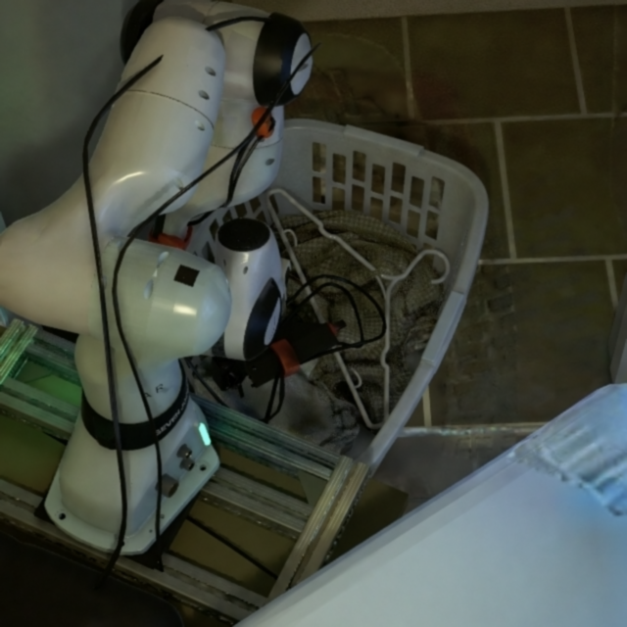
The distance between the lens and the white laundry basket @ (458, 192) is 2.2 m.
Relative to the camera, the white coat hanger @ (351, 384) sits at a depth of 2.2 m.
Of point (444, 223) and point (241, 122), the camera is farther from point (444, 223).
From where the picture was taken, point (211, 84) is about 1.5 m away.
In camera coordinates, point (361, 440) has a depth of 2.2 m.
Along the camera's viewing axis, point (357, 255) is 2.2 m out.
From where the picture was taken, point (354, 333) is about 2.2 m away.
